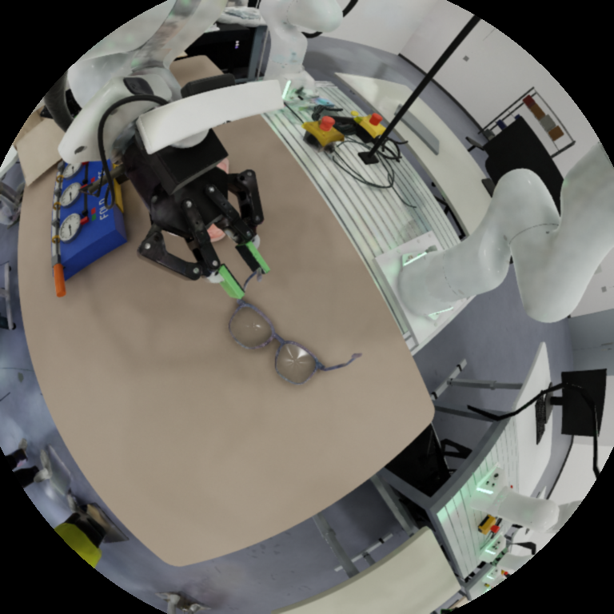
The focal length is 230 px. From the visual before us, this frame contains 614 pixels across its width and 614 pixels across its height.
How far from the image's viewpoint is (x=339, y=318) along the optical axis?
336 mm

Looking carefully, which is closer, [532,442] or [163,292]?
[163,292]

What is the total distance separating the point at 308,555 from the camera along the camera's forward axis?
37.75 inches

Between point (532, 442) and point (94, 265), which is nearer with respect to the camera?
point (94, 265)

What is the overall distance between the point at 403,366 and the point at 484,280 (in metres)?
0.213

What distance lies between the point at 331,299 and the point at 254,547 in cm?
170.1

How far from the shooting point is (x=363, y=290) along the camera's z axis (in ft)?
1.165

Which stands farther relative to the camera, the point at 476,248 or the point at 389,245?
the point at 389,245

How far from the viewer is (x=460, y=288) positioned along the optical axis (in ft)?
1.231

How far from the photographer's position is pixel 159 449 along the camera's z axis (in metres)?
0.233

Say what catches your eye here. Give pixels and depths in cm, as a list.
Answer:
- glasses (244,332): 29.1 cm
- round white dial (71,192): 20.1 cm

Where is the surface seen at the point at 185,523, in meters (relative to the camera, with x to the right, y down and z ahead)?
(-0.188, 0.336, 0.213)

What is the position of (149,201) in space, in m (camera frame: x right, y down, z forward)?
(-0.127, -0.085, 0.144)

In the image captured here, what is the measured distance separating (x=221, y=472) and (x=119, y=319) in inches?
10.07

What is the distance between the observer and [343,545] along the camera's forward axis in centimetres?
103.1

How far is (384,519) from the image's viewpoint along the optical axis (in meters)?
1.147

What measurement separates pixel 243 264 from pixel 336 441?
0.290m

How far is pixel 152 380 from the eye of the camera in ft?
0.823
